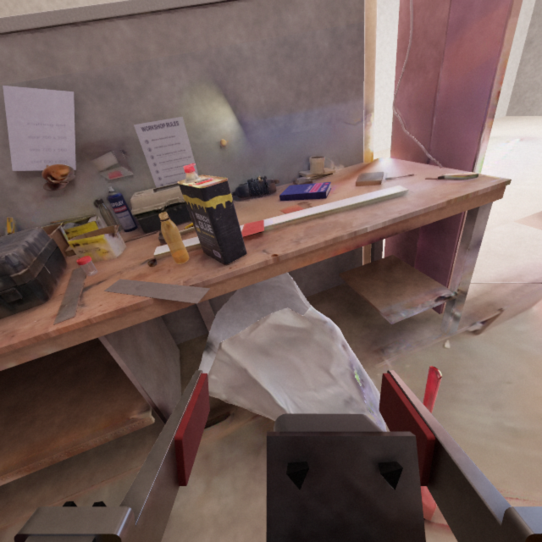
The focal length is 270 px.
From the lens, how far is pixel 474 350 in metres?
1.342

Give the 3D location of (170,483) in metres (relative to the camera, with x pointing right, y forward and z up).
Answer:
(-0.036, 0.096, -0.077)

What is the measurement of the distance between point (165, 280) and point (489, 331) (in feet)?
5.349

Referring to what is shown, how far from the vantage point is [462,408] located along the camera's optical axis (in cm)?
113.0

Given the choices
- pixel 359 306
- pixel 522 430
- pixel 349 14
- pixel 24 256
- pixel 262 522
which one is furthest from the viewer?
pixel 359 306

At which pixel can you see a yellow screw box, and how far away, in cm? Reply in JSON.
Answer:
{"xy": [110, 249], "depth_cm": 101.8}

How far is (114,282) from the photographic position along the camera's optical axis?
87.5 cm

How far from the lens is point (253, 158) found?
4.452ft

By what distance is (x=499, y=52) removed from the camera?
0.913 metres

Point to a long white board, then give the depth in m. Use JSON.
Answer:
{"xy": [362, 201], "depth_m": 1.011}

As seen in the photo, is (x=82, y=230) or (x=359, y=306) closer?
(x=82, y=230)

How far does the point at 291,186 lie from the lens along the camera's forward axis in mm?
1310

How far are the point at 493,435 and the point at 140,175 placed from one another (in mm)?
1835

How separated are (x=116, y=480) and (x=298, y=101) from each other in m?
1.907

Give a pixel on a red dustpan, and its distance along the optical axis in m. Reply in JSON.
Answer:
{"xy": [433, 373], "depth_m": 0.614}

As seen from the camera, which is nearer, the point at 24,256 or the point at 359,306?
the point at 24,256

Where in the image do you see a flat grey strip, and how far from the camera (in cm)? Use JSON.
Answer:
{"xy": [173, 294], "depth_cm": 75.0}

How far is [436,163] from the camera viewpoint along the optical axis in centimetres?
127.3

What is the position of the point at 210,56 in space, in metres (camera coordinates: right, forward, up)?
(-0.253, 1.110, 0.896)

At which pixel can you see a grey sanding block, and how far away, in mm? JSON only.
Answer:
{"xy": [373, 179], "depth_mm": 1199}

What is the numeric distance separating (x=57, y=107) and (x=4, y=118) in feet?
0.639

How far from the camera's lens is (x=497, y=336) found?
4.534 ft
